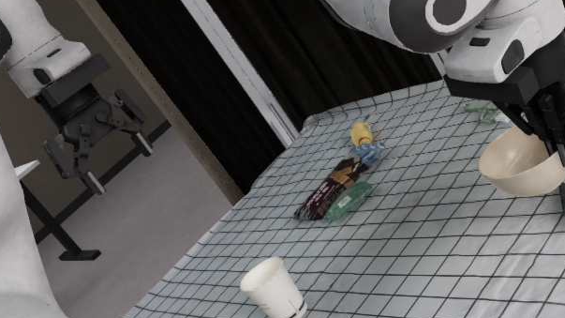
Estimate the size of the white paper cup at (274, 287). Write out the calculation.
Actual size ~ 10.3 cm
Endpoints: (254, 267), (302, 316)
Size in the image = sqrt((302 - 254)**2 + (316 - 267)**2) = 69 px
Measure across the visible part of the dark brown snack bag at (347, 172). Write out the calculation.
Actual size ~ 19.9 cm
Endpoints: (303, 219), (375, 143)
Size in the image = sqrt((375 - 303)**2 + (219 - 143)**2) = 105 px
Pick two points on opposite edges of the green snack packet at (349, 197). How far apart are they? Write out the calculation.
Actual size ~ 9.7 cm
Endpoints: (326, 219), (366, 182)
Size in the image = sqrt((366 - 326)**2 + (219 - 182)**2) = 54 px
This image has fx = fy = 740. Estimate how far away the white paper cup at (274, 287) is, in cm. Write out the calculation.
Depth = focal length * actual size / size in the image = 740 * 10.3 / 69 = 110.5 cm
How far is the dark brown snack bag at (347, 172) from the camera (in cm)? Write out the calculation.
Depth = focal length * actual size / size in the image = 740 * 19.9 / 105 = 140.2 cm
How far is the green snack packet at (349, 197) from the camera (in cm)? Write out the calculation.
Depth = focal length * actual size / size in the image = 740 * 9.7 / 54 = 132.9 cm
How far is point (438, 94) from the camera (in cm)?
148.4
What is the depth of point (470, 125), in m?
1.280
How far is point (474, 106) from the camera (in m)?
1.315
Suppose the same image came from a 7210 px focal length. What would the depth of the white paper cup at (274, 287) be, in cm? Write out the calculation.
Depth = focal length * actual size / size in the image = 7210 * 10.3 / 69 = 1076.3 cm
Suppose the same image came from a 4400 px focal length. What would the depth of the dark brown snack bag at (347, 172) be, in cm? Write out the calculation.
Depth = focal length * actual size / size in the image = 4400 * 19.9 / 105 = 833.9 cm
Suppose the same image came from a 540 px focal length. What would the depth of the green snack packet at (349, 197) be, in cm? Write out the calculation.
Depth = focal length * actual size / size in the image = 540 * 9.7 / 54 = 97.0 cm
